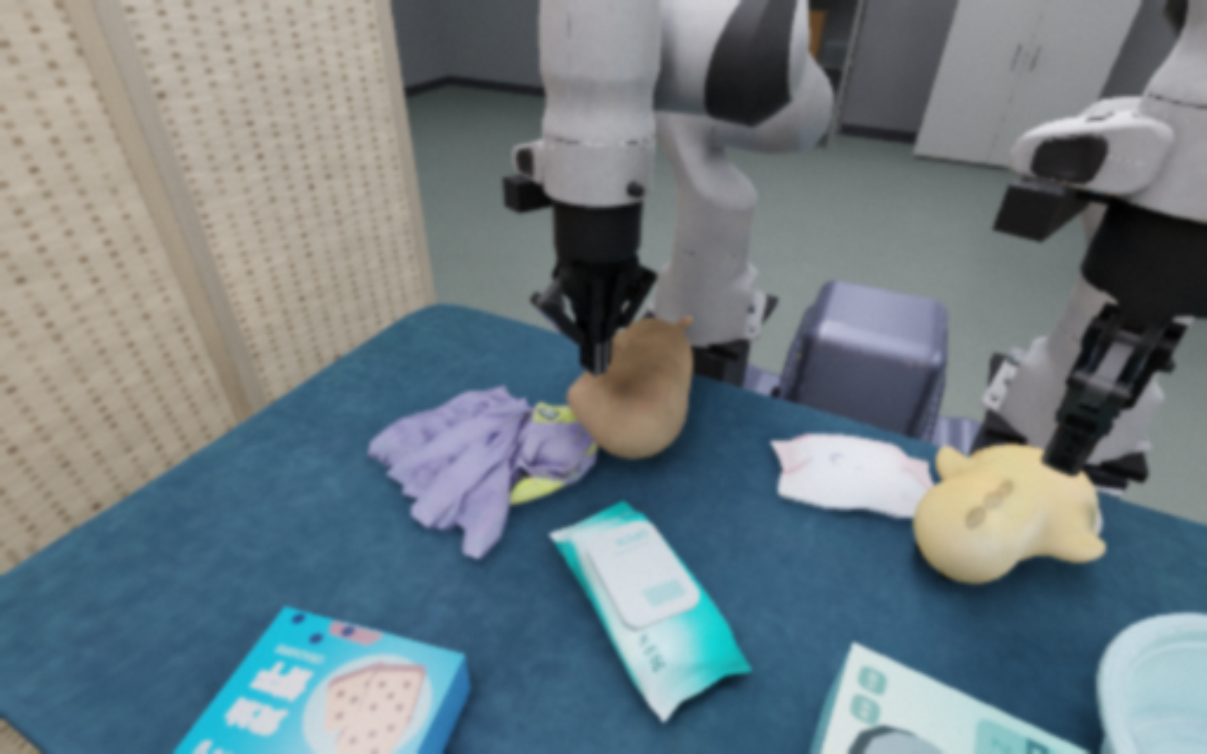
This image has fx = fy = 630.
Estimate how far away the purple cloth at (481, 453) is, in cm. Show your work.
True size ≈ 19.2 cm
Edge pixels: (412, 510), (544, 404)
Size in pixels = √((544 − 412)² + (510 − 404)²) = 169 px
Distance = focal length × true size ÷ size in pixels = 630 × 19.2 ÷ 169 = 71.6 cm
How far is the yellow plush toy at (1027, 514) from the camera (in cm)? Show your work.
True size ≈ 17.4 cm
Edge pixels: (914, 514), (1100, 514)
Size in pixels = 1100 − 914 = 186 px
Distance = focal length × true size ÷ size in pixels = 630 × 17.4 ÷ 186 = 58.9 cm
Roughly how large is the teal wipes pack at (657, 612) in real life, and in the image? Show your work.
True size ≈ 19.8 cm
Edge pixels: (601, 513), (701, 690)
Size in pixels = √((701 − 601)² + (690 − 513)²) = 203 px
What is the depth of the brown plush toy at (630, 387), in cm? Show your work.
True size ≈ 13.9 cm
Edge pixels: (570, 387), (690, 387)
Size in pixels = 690 − 570 = 120 px
Distance = focal length × true size ÷ size in pixels = 630 × 13.9 ÷ 120 = 73.0 cm
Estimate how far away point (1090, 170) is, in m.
0.315
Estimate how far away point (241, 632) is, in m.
0.559
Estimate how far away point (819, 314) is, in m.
0.994
